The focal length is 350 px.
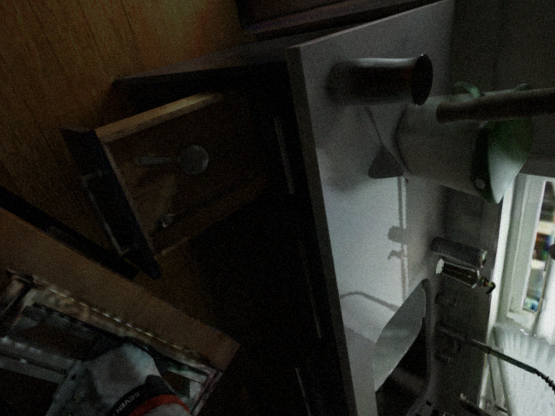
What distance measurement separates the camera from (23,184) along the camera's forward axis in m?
1.10

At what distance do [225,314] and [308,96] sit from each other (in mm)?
1217

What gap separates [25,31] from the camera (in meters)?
1.02

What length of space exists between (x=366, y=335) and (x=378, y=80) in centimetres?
71.4

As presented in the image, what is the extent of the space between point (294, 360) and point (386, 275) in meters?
0.52

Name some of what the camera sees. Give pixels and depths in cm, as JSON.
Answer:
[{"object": "metal container", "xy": [395, 79], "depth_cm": 54.9}, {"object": "open wooden drawer", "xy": [202, 119], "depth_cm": 81.6}, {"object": "cabinet", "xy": [281, 338], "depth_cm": 125.0}, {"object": "soap bottle", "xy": [471, 277], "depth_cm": 117.9}, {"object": "beige tapered cylinder", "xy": [551, 102], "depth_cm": 45.2}]

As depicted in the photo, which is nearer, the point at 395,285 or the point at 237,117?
the point at 237,117

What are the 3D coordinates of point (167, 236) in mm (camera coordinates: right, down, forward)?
(-246, 64, 770)

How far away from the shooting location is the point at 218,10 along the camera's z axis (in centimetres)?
143.6

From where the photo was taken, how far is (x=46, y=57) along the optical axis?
1.07 m

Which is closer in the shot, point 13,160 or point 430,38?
point 430,38

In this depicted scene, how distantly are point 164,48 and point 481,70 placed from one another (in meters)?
1.08

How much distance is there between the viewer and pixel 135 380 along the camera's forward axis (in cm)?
55.0

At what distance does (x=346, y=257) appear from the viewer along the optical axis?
0.82m

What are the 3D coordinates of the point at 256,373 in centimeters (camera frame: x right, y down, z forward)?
(-10.3, 79.8, 167.0)

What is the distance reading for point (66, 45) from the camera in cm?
109.8

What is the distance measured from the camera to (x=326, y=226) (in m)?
0.74

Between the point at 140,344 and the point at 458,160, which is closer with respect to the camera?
the point at 140,344
